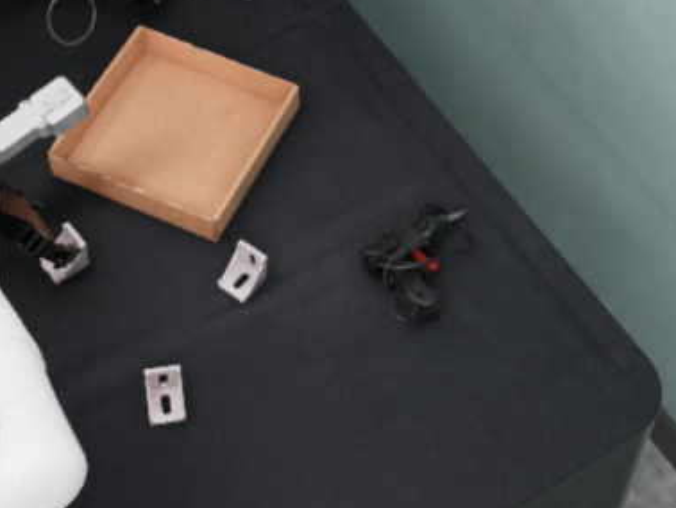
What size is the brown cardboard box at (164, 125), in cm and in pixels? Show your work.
Actual size ≈ 21.2 cm
Edges: (89, 94), (262, 166)
Size in pixels = √((262 - 89)² + (166 - 94)²) = 187 px
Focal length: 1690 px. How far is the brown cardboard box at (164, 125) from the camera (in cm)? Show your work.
Depth = focal length · actual size / size in pixels = 1690 · 21.2 / 187 = 191.6 cm
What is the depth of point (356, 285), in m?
1.76
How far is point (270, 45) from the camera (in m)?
1.96
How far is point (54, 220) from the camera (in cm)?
179.6
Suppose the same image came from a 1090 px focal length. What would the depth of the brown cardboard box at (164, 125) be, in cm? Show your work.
Depth = focal length · actual size / size in pixels = 1090 · 21.2 / 187 = 123.6 cm
